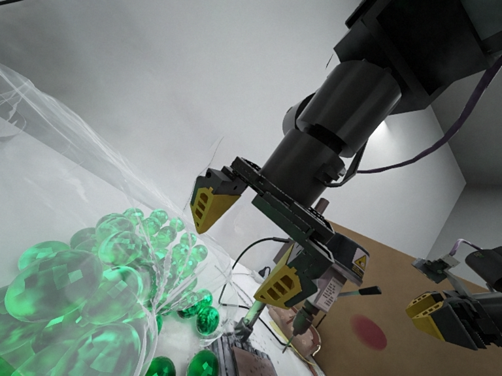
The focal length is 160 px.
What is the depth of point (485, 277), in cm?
31.0
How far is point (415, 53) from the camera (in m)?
0.109
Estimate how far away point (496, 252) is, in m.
0.318
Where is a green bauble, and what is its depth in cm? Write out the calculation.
Position in the image: (208, 326)
Opposite edges: (196, 320), (218, 320)
Size in pixels = 218 − 196 = 22 px
Real size ≈ 4.8 cm
Distance from the camera = focal length × real size / size in pixels = 160 × 4.8 / 22 = 34.9 cm
